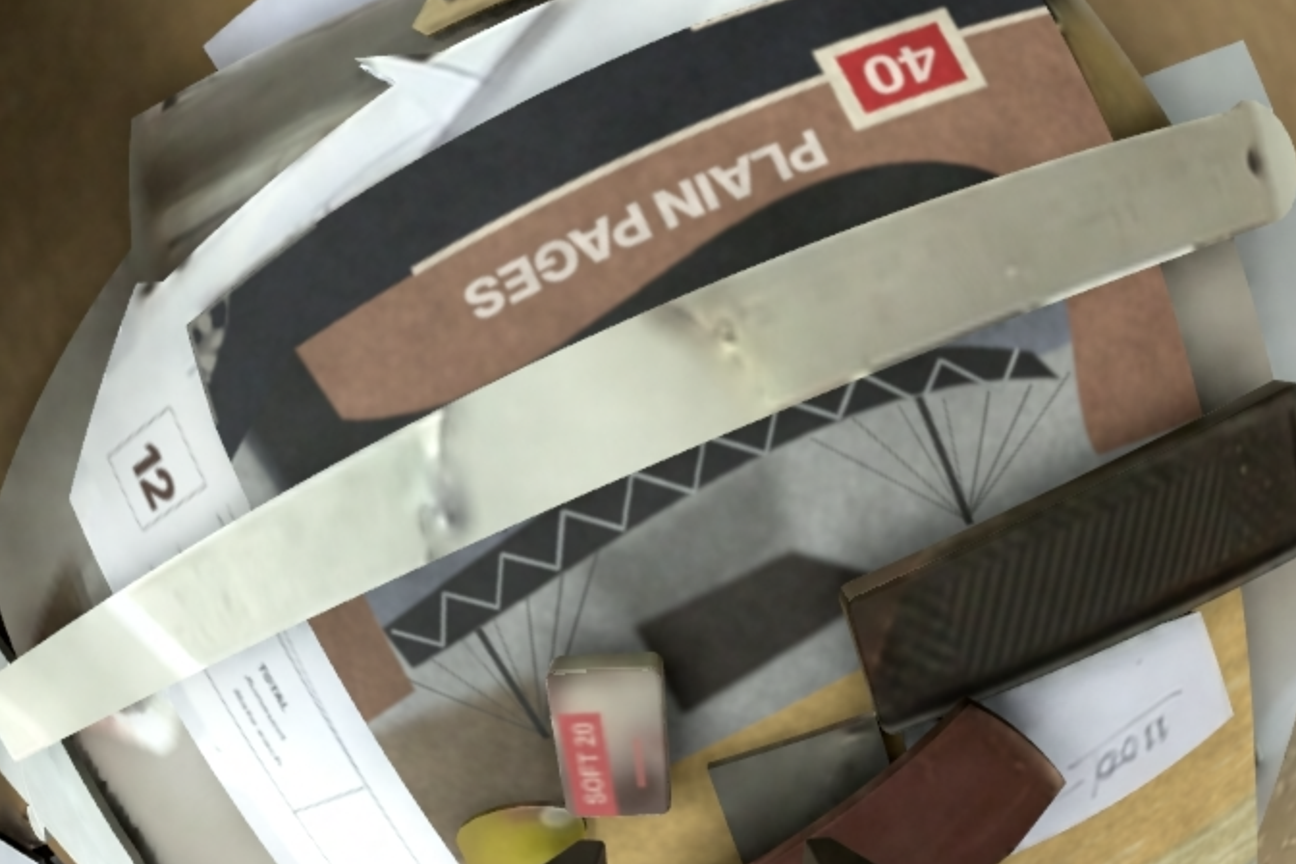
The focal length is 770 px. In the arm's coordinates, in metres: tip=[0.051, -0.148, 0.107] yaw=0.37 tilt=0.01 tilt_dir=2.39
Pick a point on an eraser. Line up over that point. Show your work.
Eraser: at (625, 691)
Spot straight below the gripper: (700, 740)
Error right in the picture ≈ -0.014 m
Error up in the picture ≈ 0.014 m
Picture right, in the arm's axes = (cos(yaw), sin(yaw)) = (cos(0.37), sin(0.37)) = (0.932, 0.362)
Picture up, in the arm's axes = (-sin(yaw), cos(yaw)) = (-0.362, 0.932)
Move = error right × picture right + error up × picture up = -0.014 × (0.932, 0.362) + 0.014 × (-0.362, 0.932) = (-0.018, 0.008) m
New position = tip + move = (0.051, -0.148) + (-0.018, 0.008) = (0.033, -0.140) m
Length of the move = √((-0.018)² + 0.008²) = 0.01970 m
Lined up to begin with (within 0.02 m)? 0.01970 < 0.02, so yes
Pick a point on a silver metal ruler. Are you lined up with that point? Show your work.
Silver metal ruler: at (427, 469)
Spot straight below the gripper: (700, 740)
Error right in the picture ≈ -0.049 m
Error up in the picture ≈ 0.052 m
Picture right, in the arm's axes = (cos(yaw), sin(yaw)) = (cos(0.37), sin(0.37)) = (0.932, 0.362)
Picture up, in the arm's axes = (-sin(yaw), cos(yaw)) = (-0.362, 0.932)
Move = error right × picture right + error up × picture up = -0.049 × (0.932, 0.362) + 0.052 × (-0.362, 0.932) = (-0.064, 0.031) m
New position = tip + move = (0.051, -0.148) + (-0.064, 0.031) = (-0.013, -0.117) m
Length of the move = √((-0.064)² + 0.031²) = 0.071 m
Lined up (within 0.02 m)? 0.071 ≥ 0.02, so no
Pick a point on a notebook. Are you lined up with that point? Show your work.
Notebook: at (440, 267)
Spot straight below the gripper: (700, 740)
Error right in the picture ≈ -0.045 m
Error up in the picture ≈ 0.088 m
Picture right, in the arm's axes = (cos(yaw), sin(yaw)) = (cos(0.37), sin(0.37)) = (0.932, 0.362)
Picture up, in the arm's axes = (-sin(yaw), cos(yaw)) = (-0.362, 0.932)
Move = error right × picture right + error up × picture up = -0.045 × (0.932, 0.362) + 0.088 × (-0.362, 0.932) = (-0.074, 0.066) m
New position = tip + move = (0.051, -0.148) + (-0.074, 0.066) = (-0.023, -0.082) m
Length of the move = √((-0.074)² + 0.066²) = 0.099 m
Lined up (within 0.02 m)? 0.099 ≥ 0.02, so no
